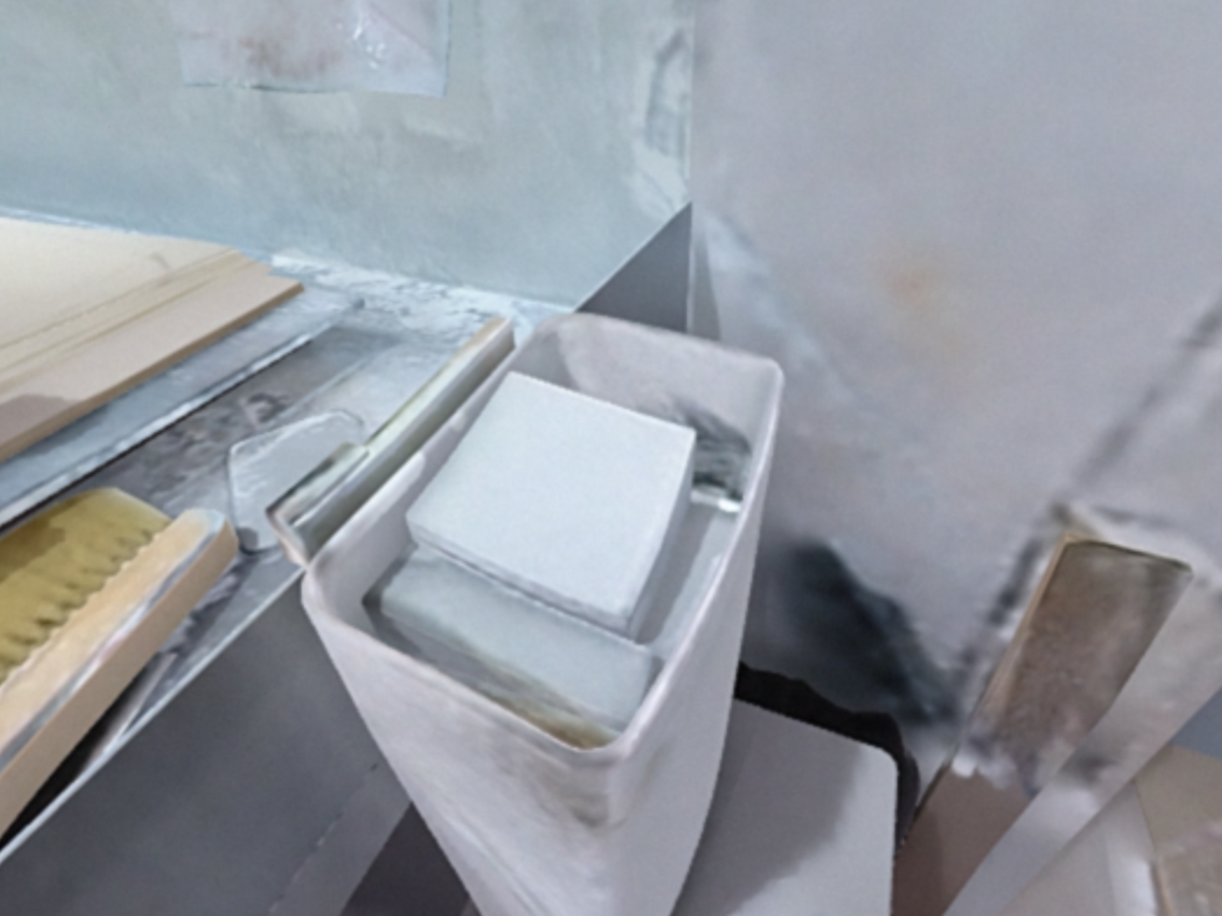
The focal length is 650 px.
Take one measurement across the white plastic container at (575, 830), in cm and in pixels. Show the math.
Real span ≈ 22.6 cm
Edges: (467, 892), (583, 313)
Span in the image = √((583 − 467)² + (892 − 313)²) = 591 px
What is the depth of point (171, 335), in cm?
37.2
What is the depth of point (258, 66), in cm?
42.1
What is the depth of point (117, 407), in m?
0.327
